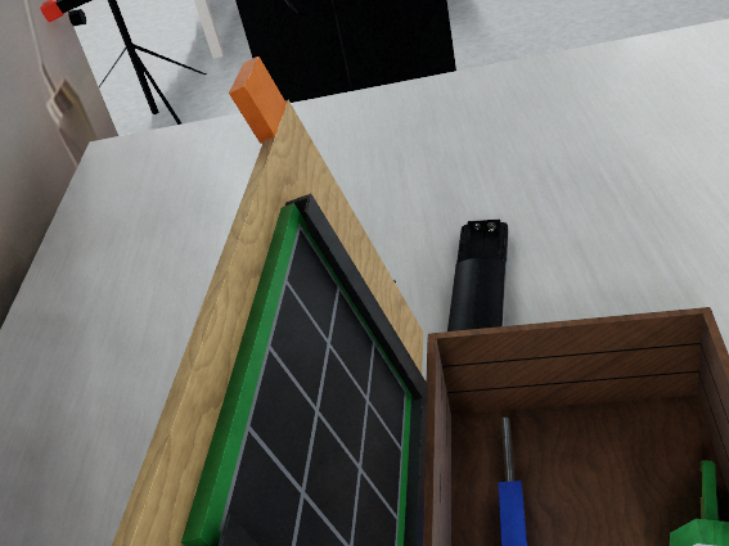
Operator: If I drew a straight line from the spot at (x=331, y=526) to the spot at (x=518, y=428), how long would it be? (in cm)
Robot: 21.7
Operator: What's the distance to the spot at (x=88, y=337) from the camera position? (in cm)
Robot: 61.6
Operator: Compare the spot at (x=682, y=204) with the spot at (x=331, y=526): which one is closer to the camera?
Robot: spot at (x=331, y=526)
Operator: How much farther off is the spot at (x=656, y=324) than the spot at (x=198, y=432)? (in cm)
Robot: 19.6
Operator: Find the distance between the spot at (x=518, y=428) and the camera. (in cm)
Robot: 45.7
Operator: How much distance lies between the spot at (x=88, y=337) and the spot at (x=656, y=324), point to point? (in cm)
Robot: 40.9
